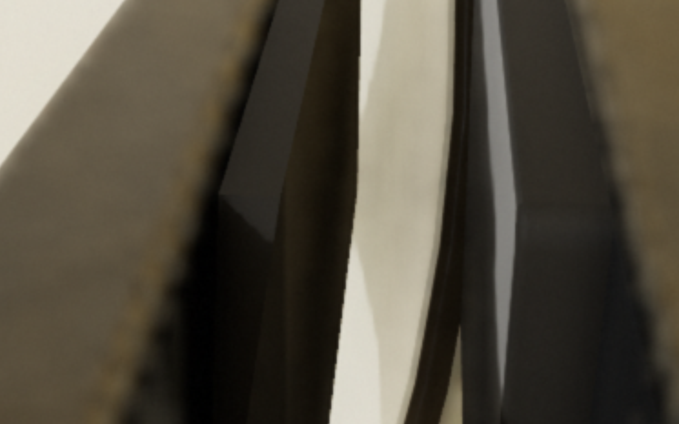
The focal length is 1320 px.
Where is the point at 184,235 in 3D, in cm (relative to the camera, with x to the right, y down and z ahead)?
(-0.5, 0.1, 4.0)

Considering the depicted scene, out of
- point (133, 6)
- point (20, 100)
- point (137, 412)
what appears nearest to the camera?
point (137, 412)

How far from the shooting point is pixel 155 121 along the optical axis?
4.5 centimetres

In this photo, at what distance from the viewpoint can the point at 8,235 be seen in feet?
0.126

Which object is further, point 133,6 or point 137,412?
point 133,6

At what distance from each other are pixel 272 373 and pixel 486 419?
0.012 m

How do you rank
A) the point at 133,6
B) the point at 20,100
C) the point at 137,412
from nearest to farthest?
the point at 137,412 → the point at 133,6 → the point at 20,100

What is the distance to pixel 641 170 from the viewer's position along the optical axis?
0.138 feet

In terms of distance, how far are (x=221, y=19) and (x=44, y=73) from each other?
0.080 metres

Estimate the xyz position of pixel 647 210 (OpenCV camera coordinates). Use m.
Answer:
(0.009, 0.000, 0.040)

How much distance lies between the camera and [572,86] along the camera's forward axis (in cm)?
5.0

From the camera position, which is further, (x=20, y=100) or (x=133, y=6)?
(x=20, y=100)

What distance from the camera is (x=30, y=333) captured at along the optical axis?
0.034 m

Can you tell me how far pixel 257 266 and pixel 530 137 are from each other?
11mm

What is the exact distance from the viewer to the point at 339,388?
0.102m

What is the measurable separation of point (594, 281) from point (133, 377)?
16 mm

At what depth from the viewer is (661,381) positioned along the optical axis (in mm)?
34

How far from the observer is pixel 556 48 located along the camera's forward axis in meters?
0.053

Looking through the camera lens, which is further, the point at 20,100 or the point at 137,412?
the point at 20,100

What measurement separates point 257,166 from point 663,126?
14mm

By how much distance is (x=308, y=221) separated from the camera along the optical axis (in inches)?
2.14

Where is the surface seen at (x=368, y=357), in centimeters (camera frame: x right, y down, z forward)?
(0.2, 1.1, 9.8)
